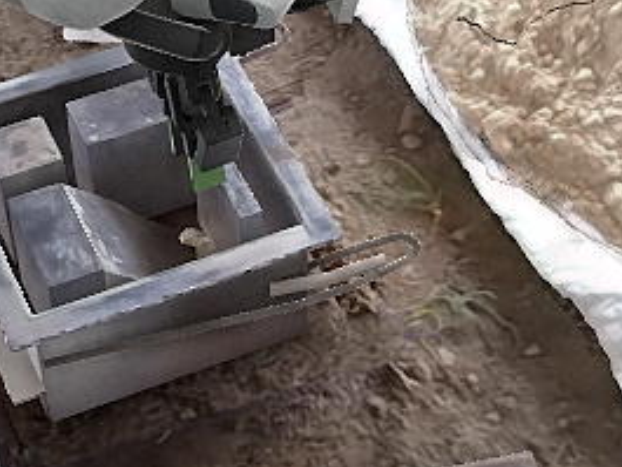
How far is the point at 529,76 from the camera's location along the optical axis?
5.183 feet

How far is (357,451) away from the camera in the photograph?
1.401m

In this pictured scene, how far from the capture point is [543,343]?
1.460 m

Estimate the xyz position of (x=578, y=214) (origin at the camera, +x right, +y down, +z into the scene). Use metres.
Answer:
(0.201, -0.014, 1.494)

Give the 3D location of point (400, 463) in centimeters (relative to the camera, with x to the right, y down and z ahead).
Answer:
(6.3, 16.1, 138.7)

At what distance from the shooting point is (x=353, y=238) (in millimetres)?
1529

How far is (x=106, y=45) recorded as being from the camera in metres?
1.693

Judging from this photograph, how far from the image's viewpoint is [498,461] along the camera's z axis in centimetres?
137.2

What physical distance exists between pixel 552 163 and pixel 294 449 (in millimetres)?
309

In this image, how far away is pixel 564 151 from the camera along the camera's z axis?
1525mm

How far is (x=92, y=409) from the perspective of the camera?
56.16 inches
